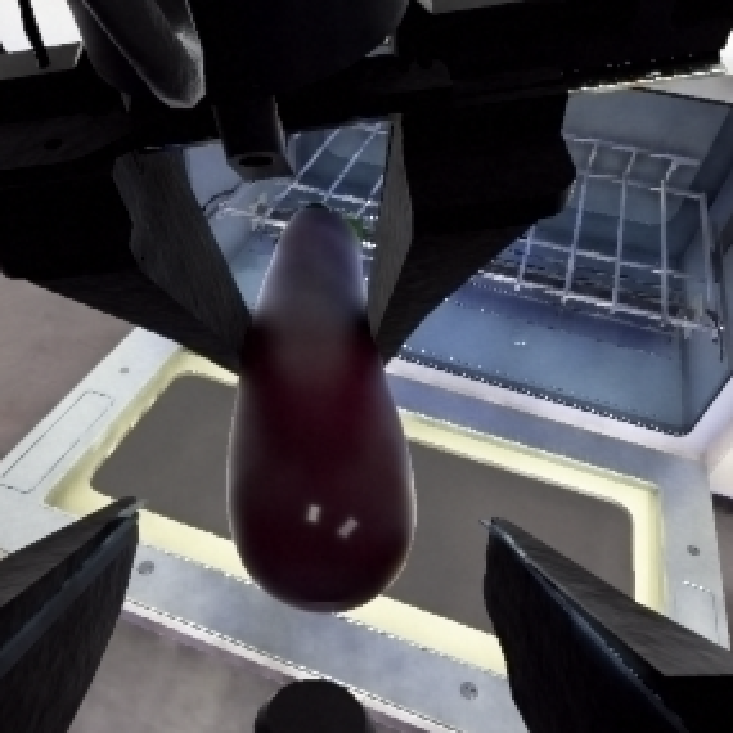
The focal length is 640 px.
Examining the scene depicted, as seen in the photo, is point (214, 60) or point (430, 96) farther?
point (430, 96)

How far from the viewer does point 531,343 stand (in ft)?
1.192

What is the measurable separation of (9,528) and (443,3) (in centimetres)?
22.0

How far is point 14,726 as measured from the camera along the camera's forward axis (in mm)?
82

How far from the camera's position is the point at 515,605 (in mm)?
115

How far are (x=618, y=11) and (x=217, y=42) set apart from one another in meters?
0.075

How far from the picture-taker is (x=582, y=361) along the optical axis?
1.170 feet

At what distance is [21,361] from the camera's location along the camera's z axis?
0.363m

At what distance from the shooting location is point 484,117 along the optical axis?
0.404 feet

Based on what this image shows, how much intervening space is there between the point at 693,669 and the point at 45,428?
26.0 centimetres

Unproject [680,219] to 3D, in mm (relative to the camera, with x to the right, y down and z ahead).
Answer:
(194, -89, 431)

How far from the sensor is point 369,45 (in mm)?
104

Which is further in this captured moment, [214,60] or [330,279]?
[330,279]

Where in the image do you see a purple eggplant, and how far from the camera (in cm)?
(322, 538), 11.5 cm

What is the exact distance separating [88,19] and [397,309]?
8.3cm

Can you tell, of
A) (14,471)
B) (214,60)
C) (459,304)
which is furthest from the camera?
(459,304)

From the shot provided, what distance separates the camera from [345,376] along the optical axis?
141 millimetres

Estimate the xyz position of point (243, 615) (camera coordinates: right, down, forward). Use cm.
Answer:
(-4.3, 8.7, 21.1)
